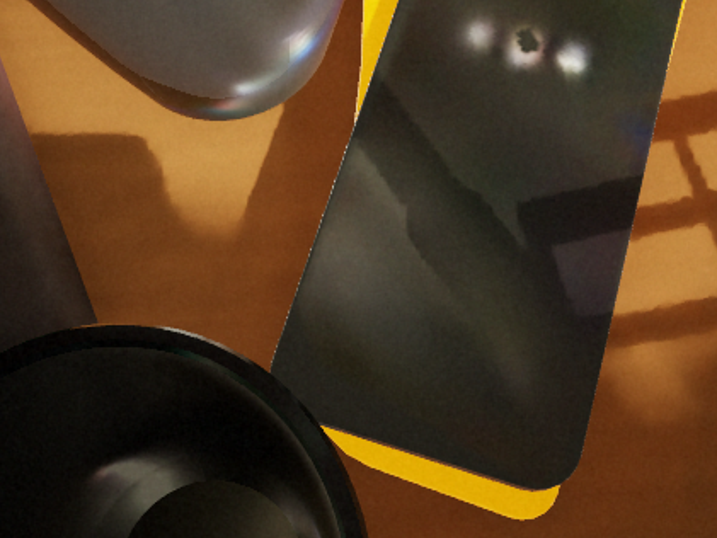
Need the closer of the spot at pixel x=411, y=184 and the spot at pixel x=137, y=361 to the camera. The spot at pixel x=137, y=361.
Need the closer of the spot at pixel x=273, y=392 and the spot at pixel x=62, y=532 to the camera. The spot at pixel x=273, y=392.
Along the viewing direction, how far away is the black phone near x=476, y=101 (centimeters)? 20.7 cm.
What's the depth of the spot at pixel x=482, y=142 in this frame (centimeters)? 20.3 cm.
